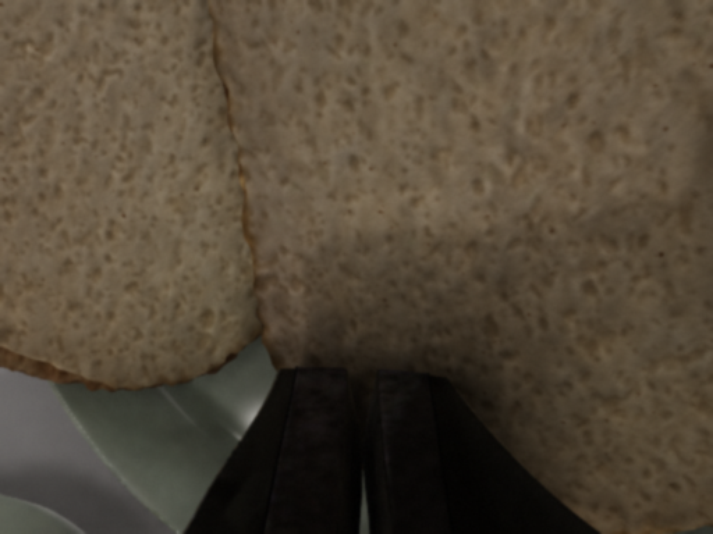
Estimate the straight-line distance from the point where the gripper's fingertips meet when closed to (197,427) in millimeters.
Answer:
51

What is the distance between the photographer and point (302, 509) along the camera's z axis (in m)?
0.073

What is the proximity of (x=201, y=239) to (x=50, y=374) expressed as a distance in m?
0.044

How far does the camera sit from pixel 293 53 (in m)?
0.095

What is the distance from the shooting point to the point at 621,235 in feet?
0.300

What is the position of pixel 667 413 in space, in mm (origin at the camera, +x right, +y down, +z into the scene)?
(50, 24, 100)

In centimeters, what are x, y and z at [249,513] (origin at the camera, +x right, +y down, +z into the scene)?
(-1.2, 2.9, 7.3)

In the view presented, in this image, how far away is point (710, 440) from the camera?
9.8cm

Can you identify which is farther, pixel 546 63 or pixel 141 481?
pixel 141 481

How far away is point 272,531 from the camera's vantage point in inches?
2.71

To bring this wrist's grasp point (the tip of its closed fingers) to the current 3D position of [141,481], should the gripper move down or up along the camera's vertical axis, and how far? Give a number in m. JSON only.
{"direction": "down", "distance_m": 0.020}

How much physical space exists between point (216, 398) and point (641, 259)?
0.100 metres

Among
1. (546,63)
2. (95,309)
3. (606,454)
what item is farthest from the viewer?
(95,309)

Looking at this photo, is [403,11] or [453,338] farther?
[453,338]

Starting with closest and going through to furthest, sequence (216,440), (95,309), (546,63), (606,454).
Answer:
(546,63) → (606,454) → (95,309) → (216,440)

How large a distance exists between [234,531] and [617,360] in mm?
64

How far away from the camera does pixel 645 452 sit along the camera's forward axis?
0.103 m

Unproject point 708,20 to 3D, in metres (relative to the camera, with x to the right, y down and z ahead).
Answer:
(0.044, -0.031, 0.078)

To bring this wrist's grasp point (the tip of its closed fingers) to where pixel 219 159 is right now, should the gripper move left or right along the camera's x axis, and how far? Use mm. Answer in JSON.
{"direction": "left", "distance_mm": 27}

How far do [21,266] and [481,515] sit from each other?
9.9 cm

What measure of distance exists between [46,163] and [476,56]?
0.081m

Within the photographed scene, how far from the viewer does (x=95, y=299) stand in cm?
12.6

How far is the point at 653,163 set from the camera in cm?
8.6

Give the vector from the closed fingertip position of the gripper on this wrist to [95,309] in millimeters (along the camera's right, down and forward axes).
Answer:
(-54, -20, 6)

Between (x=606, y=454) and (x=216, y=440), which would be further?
(x=216, y=440)

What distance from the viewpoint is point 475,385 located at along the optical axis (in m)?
0.110

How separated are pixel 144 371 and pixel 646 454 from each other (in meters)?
0.098
